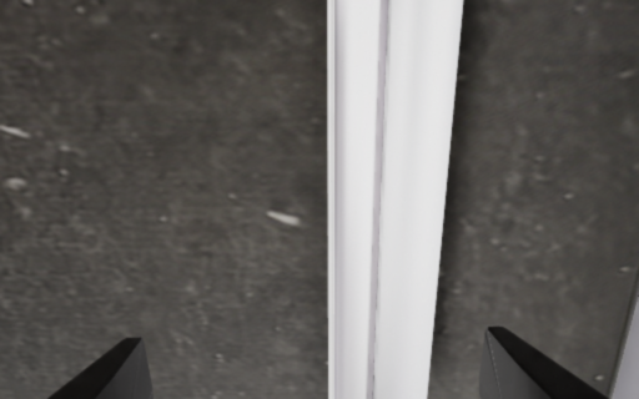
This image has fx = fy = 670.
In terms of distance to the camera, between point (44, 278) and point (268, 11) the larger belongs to point (44, 278).
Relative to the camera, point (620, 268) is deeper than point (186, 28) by 6.0 cm.
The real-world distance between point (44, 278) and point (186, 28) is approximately 13.9 cm.
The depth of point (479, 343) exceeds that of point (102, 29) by 8.1 cm.
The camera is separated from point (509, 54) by 26.8 cm.
